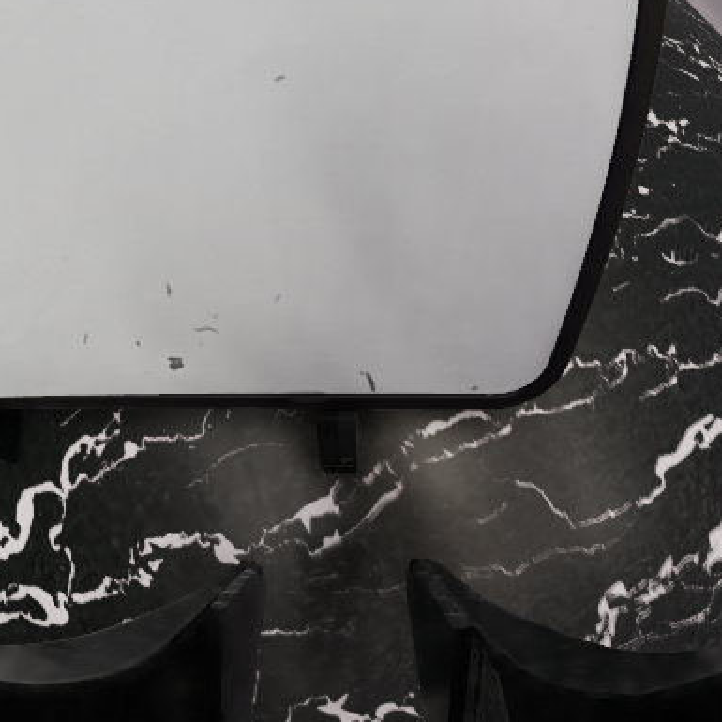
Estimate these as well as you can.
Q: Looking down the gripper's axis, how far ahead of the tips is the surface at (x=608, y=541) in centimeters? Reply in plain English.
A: For the fingertips to be even with the surface at (x=608, y=541), the arm must advance 2.7 cm.
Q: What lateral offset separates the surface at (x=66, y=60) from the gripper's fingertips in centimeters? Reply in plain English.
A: The side offset from the fingertips to the surface at (x=66, y=60) works out to 5.5 cm to the left.
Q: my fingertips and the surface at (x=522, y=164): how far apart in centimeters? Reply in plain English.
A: Straight-line range from the fingertips to the surface at (x=522, y=164): 10.3 cm.
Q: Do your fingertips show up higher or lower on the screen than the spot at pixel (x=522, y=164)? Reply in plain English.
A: In the frame, the fingertips appear lower than the spot at pixel (x=522, y=164).
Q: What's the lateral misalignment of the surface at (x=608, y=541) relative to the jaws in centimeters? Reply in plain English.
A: Taken left-right from the claw, the surface at (x=608, y=541) is located 11.0 cm to the right.
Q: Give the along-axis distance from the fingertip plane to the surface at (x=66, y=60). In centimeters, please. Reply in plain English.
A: Counting only the direction the gripper points, the surface at (x=66, y=60) is ahead of the jaw tips by 2.0 cm.
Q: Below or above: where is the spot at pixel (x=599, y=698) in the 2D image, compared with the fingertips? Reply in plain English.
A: In the 2D image, the spot at pixel (x=599, y=698) is below the fingertips.
